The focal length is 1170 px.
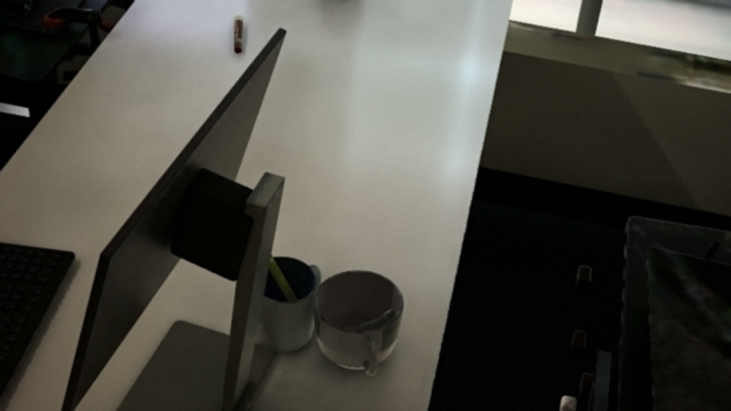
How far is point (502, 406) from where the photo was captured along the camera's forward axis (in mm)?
2793

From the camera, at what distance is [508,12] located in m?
2.561

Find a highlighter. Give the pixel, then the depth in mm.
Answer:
(289, 293), 1750 mm

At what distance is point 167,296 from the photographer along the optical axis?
1.812m

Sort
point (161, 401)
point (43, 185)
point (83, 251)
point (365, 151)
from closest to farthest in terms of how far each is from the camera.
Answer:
1. point (161, 401)
2. point (83, 251)
3. point (43, 185)
4. point (365, 151)

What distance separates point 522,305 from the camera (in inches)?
120.71

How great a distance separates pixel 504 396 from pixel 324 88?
3.168 feet

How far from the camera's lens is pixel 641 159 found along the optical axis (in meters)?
3.148

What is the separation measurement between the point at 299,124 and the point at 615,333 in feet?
4.014

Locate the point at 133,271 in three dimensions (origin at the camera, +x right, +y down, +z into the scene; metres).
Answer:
(-0.261, 0.075, 1.321)

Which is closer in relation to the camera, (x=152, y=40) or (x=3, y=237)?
(x=3, y=237)

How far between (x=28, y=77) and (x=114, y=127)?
0.714 feet

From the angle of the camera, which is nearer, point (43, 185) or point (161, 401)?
point (161, 401)

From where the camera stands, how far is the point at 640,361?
6.151ft

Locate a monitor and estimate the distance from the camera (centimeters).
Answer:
(227, 219), 139.7 centimeters

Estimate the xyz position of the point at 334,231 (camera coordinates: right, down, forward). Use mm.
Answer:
(-52, 44, 1957)

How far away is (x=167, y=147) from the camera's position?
6.896 feet

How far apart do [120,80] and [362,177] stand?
0.535 meters

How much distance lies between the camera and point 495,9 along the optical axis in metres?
2.566
